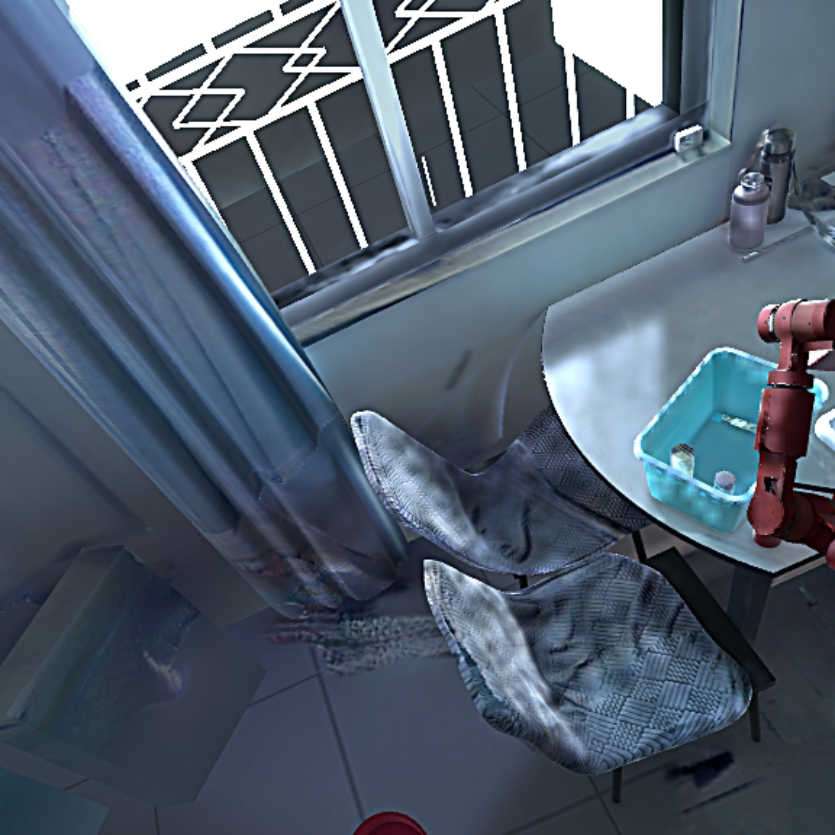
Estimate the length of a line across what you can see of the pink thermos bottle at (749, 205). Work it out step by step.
Physical size ~ 18.7 cm
Endpoints: (744, 249), (754, 172)
Apparent size = sqrt((754 - 744)**2 + (249 - 172)**2) = 78 px
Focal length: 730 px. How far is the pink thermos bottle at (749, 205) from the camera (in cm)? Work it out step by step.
Distance = focal length * physical size / apparent size = 730 * 18.7 / 78 = 175.0 cm
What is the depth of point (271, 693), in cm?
228.7
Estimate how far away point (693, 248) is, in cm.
183.2
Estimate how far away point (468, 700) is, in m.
2.08
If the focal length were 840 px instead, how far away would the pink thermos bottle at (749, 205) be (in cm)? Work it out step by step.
Distance = focal length * physical size / apparent size = 840 * 18.7 / 78 = 201.4 cm
